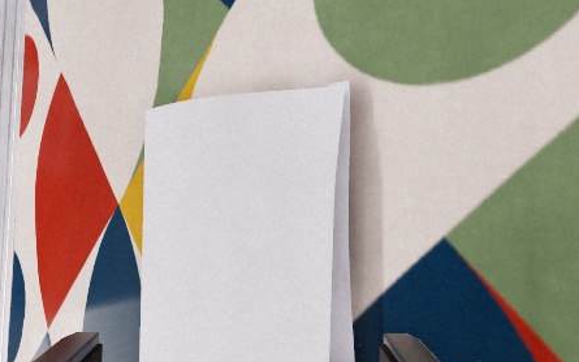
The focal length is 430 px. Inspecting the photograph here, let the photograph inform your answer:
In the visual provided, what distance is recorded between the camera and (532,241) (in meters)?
0.140

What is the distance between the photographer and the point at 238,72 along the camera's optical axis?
228 millimetres

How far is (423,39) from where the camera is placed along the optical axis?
0.531 ft

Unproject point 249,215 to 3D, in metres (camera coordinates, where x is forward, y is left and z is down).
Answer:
(0.192, 0.018, 0.015)

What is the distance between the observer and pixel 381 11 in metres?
0.173

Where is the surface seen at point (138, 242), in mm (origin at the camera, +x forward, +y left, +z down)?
(290, 102, 41)

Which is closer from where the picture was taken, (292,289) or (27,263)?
(292,289)

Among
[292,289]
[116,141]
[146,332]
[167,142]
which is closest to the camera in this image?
[292,289]

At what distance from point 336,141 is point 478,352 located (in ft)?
0.286

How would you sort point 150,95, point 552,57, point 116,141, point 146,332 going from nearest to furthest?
point 552,57
point 146,332
point 150,95
point 116,141

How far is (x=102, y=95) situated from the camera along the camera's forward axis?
1.082 ft

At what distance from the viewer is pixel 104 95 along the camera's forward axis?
1.073 feet

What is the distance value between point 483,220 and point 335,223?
5.6cm

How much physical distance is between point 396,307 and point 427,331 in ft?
0.044

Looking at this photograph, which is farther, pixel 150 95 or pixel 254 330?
pixel 150 95

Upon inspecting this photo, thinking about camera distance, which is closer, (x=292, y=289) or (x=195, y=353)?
(x=292, y=289)

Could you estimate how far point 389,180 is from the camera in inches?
6.75

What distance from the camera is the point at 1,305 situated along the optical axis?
1.542ft

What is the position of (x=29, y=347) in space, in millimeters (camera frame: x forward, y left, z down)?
(408, 244, 154)

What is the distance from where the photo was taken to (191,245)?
0.707ft

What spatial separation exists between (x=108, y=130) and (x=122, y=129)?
22 millimetres

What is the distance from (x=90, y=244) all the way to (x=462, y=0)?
1.007 ft

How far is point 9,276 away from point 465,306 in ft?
1.551
